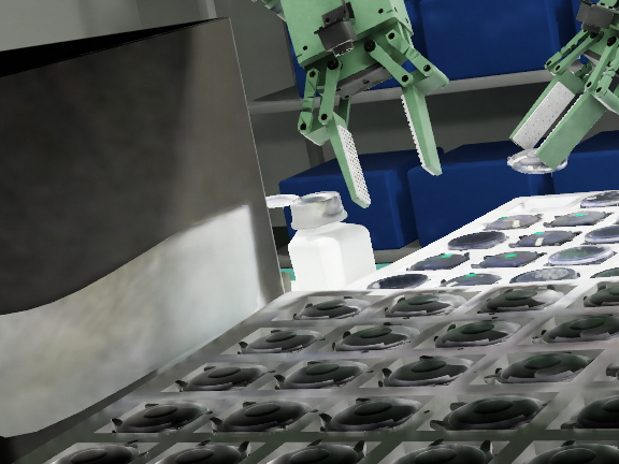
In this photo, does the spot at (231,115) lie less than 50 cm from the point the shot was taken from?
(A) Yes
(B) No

(B)

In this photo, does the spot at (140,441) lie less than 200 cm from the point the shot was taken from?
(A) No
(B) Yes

(B)

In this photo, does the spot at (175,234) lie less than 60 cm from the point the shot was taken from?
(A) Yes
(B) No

(B)

